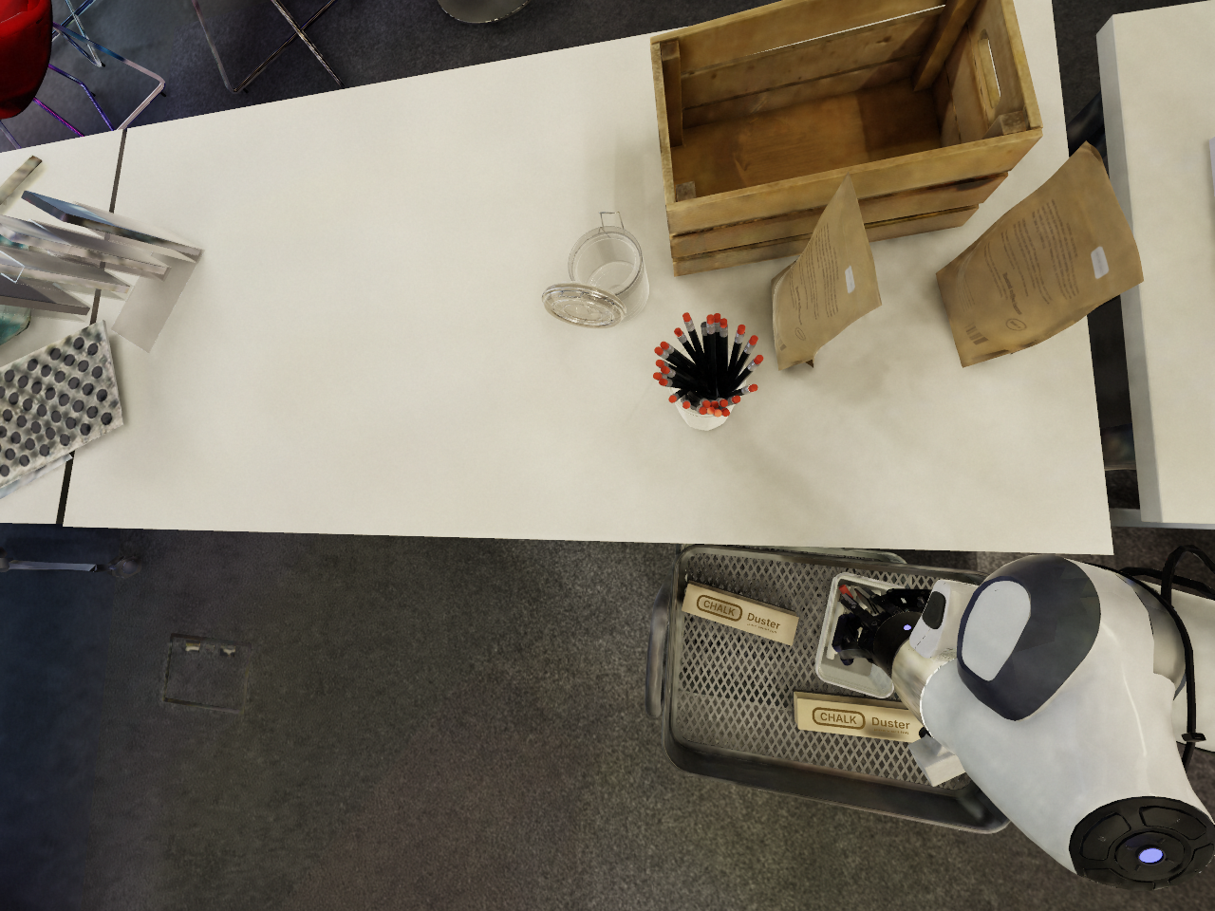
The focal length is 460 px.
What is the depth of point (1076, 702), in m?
0.274
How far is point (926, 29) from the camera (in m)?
0.539
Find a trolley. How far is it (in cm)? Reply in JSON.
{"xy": [976, 810], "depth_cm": 54.7}
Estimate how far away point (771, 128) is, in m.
0.626
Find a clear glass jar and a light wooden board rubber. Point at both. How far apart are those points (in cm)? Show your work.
Clear glass jar: pixel (599, 268), depth ~ 64.6 cm
Light wooden board rubber: pixel (768, 613), depth ~ 61.0 cm
Offset across the image ~ 51.9 cm
Depth offset = 64.6 - 61.0 = 3.6 cm
Distance = sqrt(offset across the image**2 + depth offset**2) = sqrt(51.9**2 + 3.6**2) = 52.0 cm
